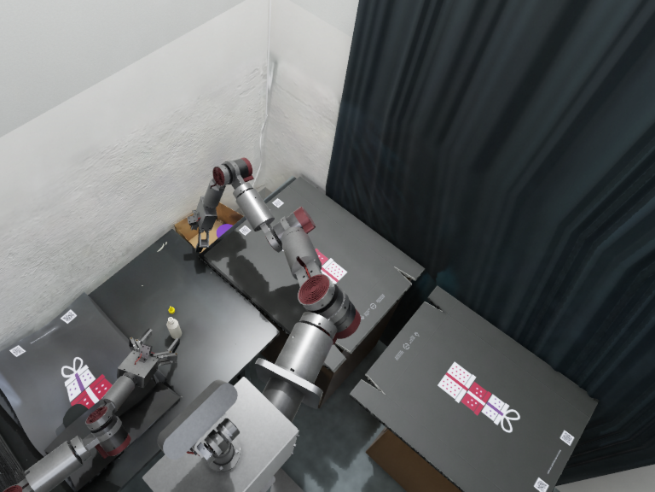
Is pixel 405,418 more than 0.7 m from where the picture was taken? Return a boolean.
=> True
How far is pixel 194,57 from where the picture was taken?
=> 1.42 m.
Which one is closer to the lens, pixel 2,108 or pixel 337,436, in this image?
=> Pixel 2,108.
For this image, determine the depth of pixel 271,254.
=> 1.77 m.
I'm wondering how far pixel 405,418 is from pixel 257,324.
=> 0.55 m.
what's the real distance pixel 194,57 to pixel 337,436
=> 1.65 m.
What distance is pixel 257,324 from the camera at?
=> 1.66 m.
